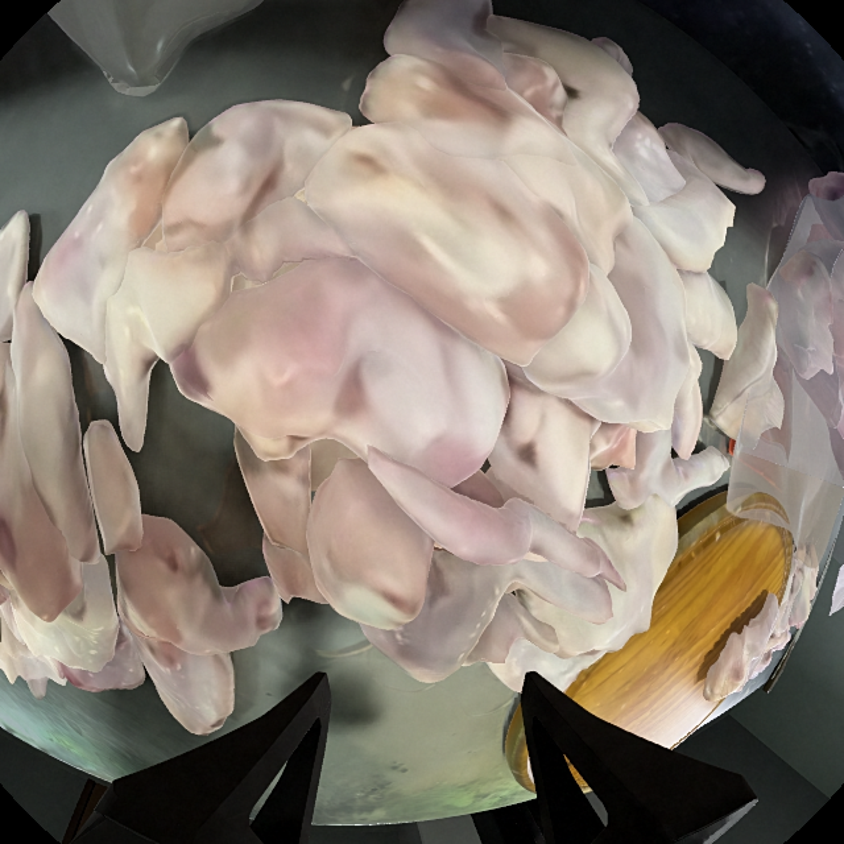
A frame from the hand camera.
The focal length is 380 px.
**Which is the closer one to the gripper tips, the pink chicken wing at (168, 665) or point (641, 257)?**
the pink chicken wing at (168, 665)

**What is the depth gap between the gripper fingertips and point (566, 16), along the approach direction only?**
80 mm

**to get to point (686, 735), which way does the gripper go and how far on each axis**
265 mm to the right, 249 mm down and 96 mm forward

**How far is point (566, 16) displaced sideways from the gripper fingers?**
91 mm to the right

**In the end effector's frame, where vertically is point (566, 16) compared with the gripper's line of pointing?**
334 mm up

